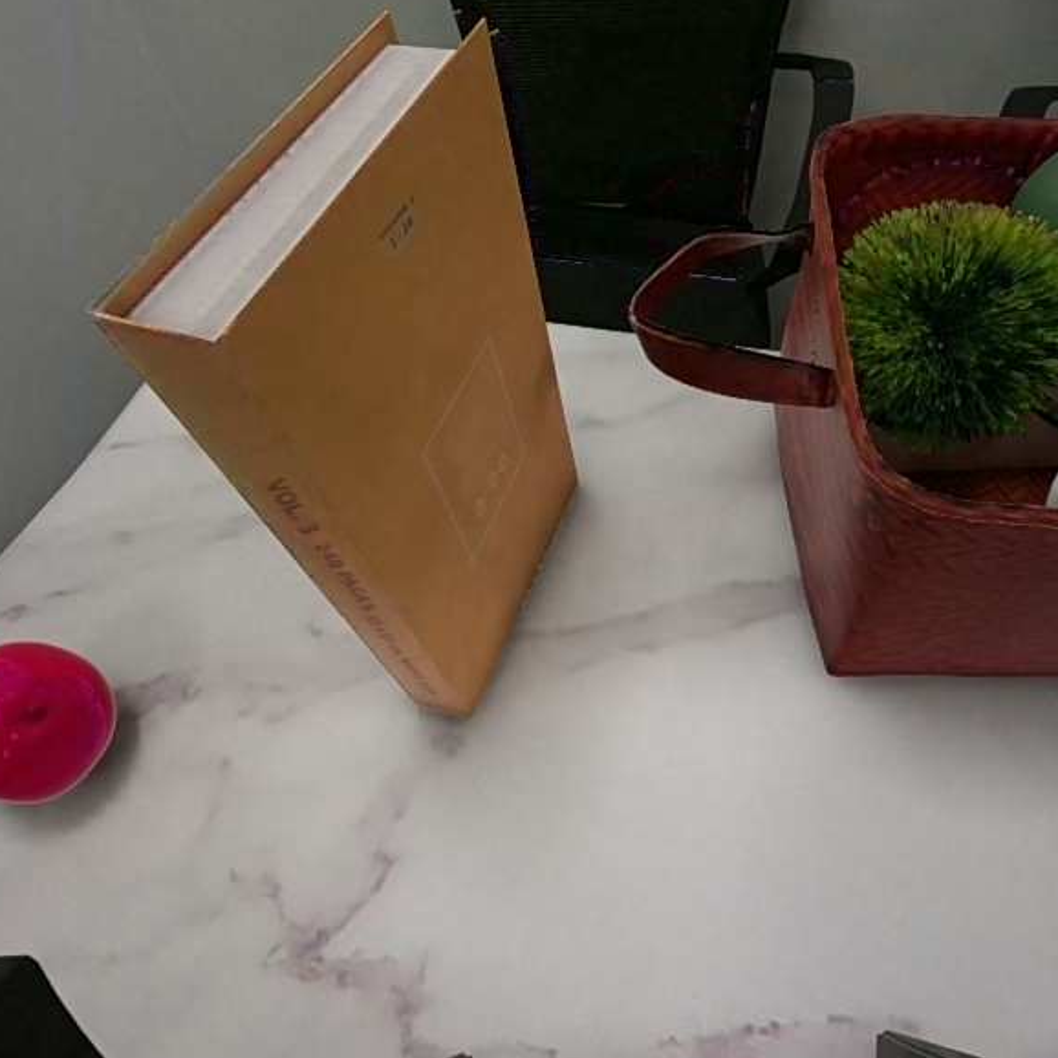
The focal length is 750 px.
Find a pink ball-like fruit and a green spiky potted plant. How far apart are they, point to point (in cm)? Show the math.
Pink ball-like fruit: pixel (61, 729), depth ≈ 36.0 cm
Green spiky potted plant: pixel (927, 277), depth ≈ 31.7 cm
Offset in the image plane ≈ 44.7 cm
Depth offset = 36.0 − 31.7 = 4.3 cm
Straight-line distance = √(offset in the image plane² + depth offset²) = √(44.7² + 4.3²) = 44.9 cm
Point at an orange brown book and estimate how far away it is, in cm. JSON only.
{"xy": [432, 529], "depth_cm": 31.0}
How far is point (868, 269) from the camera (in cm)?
32.7
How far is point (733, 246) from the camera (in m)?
0.379
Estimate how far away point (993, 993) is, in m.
0.321
